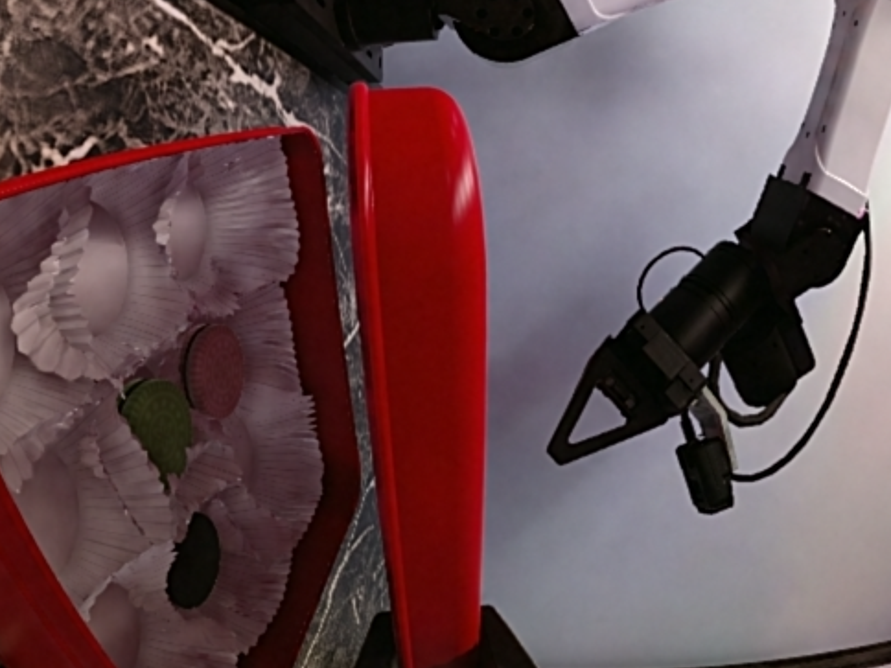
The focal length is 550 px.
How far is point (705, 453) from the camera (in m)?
0.333
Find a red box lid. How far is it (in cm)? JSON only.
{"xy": [426, 422], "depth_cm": 6.2}
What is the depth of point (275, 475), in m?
0.277
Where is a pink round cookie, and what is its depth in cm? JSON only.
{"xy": [208, 380], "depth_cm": 21.2}
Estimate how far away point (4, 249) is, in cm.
11.3
